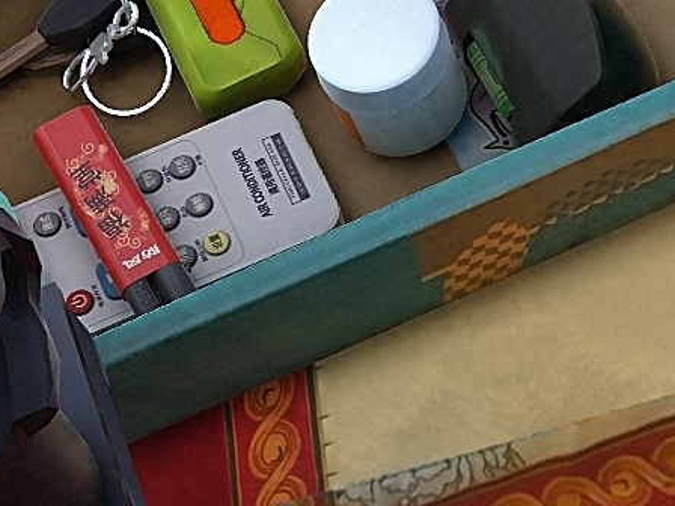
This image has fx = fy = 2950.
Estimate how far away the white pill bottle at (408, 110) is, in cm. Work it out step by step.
True size: about 3.9 cm
Endpoints: (351, 136), (466, 85)
Size in the image = sqrt((466 - 351)^2 + (136 - 85)^2) = 126 px
Depth = focal length * true size / size in the image = 2950 * 3.9 / 126 = 91.3 cm
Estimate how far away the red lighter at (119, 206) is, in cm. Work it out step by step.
True size: about 2.1 cm
Endpoints: (82, 228), (143, 194)
Size in the image = sqrt((143 - 82)^2 + (228 - 194)^2) = 70 px
Depth = focal length * true size / size in the image = 2950 * 2.1 / 70 = 88.5 cm
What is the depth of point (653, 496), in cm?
85.2
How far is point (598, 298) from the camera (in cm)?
88.9
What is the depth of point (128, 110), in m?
0.949
